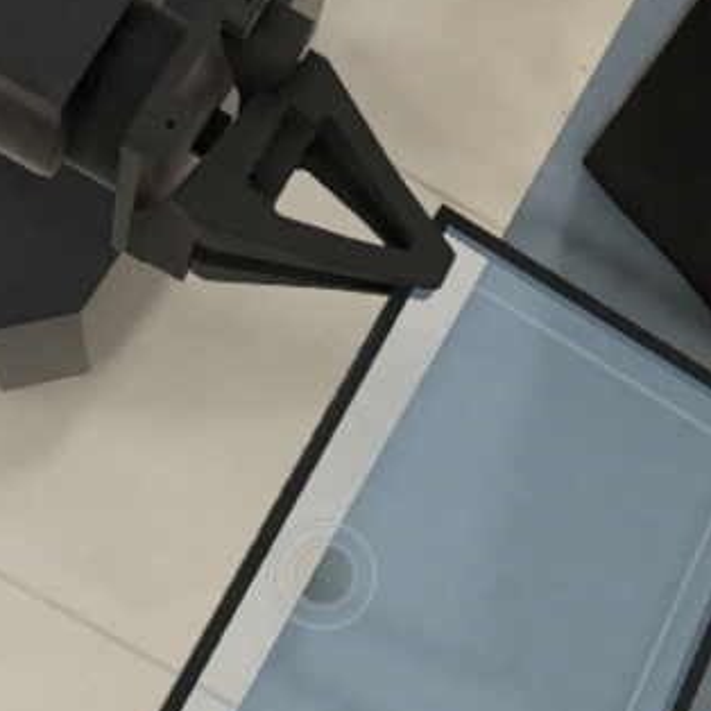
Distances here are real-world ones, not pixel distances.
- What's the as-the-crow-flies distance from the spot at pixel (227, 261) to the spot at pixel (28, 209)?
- Measured point to point, the spot at pixel (227, 261) and the spot at pixel (28, 209) are 737 mm apart.
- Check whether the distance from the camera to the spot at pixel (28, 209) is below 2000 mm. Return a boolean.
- true
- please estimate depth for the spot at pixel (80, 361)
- Along the camera's viewing axis, the spot at pixel (80, 361) is 1204 mm out.
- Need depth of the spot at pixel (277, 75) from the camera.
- The spot at pixel (277, 75) has a depth from the camera of 357 mm.
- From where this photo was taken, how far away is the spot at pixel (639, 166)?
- Seen from the camera, the spot at pixel (639, 166) lies at a depth of 563 mm.
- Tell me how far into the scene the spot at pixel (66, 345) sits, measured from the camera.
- The distance from the camera to the spot at pixel (66, 345) is 1141 mm.
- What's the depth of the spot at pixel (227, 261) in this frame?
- Looking through the camera, the spot at pixel (227, 261) is about 387 mm away.
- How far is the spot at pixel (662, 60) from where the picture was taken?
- Measured from the camera, the spot at pixel (662, 60) is 492 mm away.
